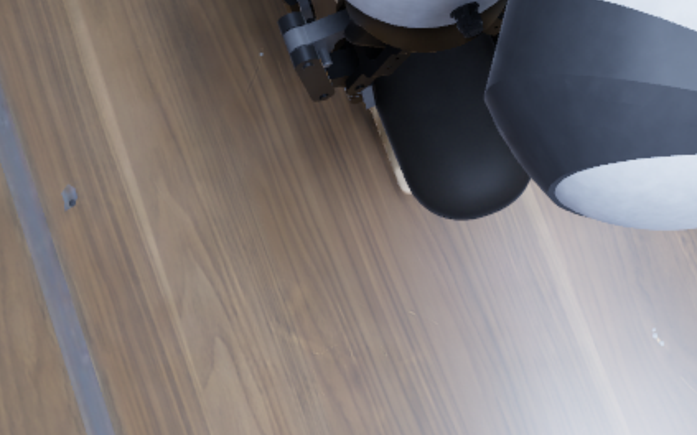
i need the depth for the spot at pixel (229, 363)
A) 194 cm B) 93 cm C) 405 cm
B

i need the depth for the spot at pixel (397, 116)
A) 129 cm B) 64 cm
B

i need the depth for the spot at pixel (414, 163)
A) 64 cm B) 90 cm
A

